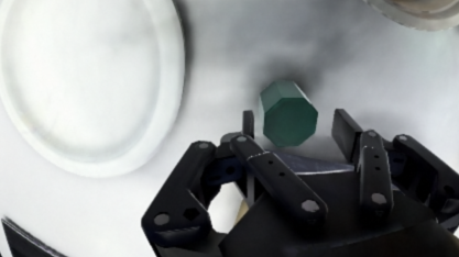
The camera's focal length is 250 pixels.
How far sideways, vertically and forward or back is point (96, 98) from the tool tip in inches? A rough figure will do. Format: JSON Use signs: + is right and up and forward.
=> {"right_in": -7, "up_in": 0, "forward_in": 1}
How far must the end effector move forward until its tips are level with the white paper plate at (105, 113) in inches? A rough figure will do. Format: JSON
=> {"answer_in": 1}
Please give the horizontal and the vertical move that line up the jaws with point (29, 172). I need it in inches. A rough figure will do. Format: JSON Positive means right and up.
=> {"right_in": -13, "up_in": -3}
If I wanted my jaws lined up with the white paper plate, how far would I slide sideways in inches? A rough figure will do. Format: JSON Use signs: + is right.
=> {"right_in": -6}
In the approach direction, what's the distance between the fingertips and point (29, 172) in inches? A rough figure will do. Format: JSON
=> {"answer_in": 1}
